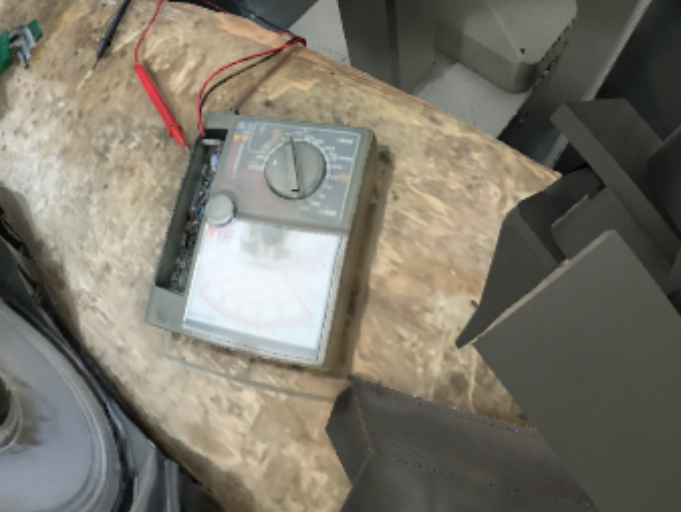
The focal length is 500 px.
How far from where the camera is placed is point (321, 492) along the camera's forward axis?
0.289 metres

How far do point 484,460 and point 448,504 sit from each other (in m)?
0.037

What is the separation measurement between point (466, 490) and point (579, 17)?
4.422ft

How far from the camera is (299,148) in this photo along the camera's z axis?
30.4 centimetres

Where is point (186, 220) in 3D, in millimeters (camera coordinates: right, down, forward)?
(-106, -23, 330)

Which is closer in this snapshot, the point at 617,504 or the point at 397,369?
the point at 617,504

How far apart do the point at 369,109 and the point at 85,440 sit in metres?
0.282

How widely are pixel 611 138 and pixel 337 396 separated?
0.743ft

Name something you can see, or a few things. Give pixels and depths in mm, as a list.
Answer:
- grey analog multimeter [246,265]: 296 mm

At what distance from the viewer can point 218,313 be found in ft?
0.962

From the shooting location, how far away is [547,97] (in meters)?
1.127

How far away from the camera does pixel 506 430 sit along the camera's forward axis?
26.2 centimetres

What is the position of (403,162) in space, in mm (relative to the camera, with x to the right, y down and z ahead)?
(42, -63, 326)

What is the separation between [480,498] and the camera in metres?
0.268

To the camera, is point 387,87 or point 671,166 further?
point 387,87

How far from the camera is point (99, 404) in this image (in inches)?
11.26

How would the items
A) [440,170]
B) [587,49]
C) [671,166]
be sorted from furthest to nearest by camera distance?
[587,49], [440,170], [671,166]

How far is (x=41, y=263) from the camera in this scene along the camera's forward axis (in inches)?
14.23
